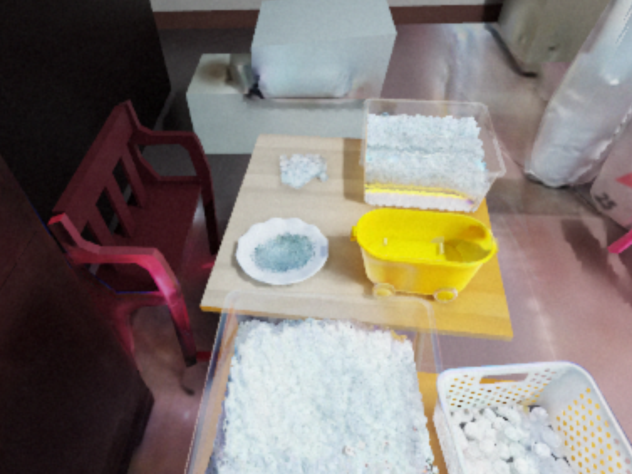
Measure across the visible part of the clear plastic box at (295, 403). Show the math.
True span ≈ 30.8 cm
Endpoints: (201, 399), (450, 412)
Span in the image = √((450 − 201)² + (412 − 399)²) = 249 px
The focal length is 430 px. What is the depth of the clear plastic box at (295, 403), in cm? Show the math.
Depth = focal length × true span ÷ span in the image = 430 × 30.8 ÷ 249 = 53.2 cm
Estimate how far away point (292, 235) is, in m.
0.915
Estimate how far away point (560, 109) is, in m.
1.636
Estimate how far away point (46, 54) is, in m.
1.294
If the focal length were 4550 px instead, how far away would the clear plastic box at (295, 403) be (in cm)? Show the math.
Depth = focal length × true span ÷ span in the image = 4550 × 30.8 ÷ 249 = 562.8 cm
